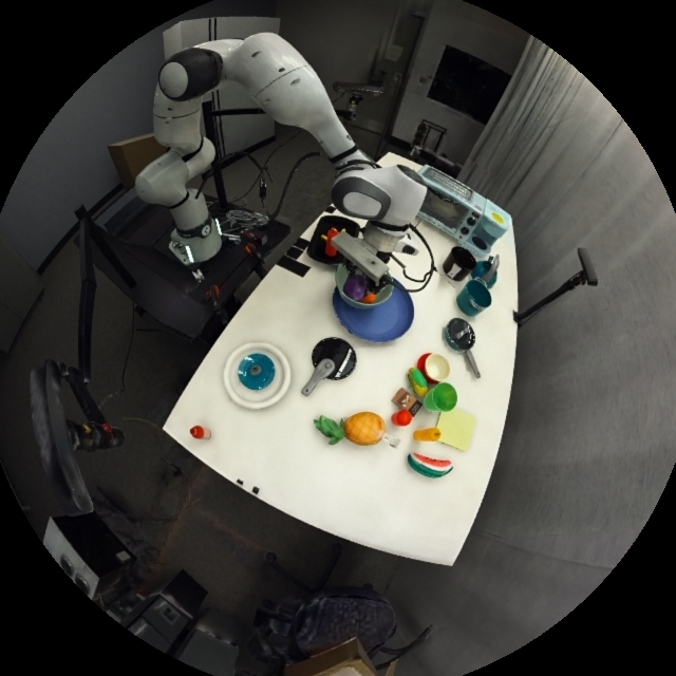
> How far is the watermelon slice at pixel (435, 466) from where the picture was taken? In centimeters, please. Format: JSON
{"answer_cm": 52.9}
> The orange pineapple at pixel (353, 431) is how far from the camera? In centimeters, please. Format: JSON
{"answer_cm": 52.9}
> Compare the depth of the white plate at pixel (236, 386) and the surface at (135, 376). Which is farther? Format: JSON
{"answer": "surface at (135, 376)"}
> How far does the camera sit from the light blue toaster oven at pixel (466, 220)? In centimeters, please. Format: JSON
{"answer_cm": 83.1}
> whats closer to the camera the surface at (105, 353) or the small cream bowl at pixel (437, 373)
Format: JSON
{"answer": "small cream bowl at pixel (437, 373)"}
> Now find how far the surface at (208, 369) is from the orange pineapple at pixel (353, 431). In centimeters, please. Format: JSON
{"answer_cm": 40.8}
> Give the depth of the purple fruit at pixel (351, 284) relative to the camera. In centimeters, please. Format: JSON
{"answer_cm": 63.4}
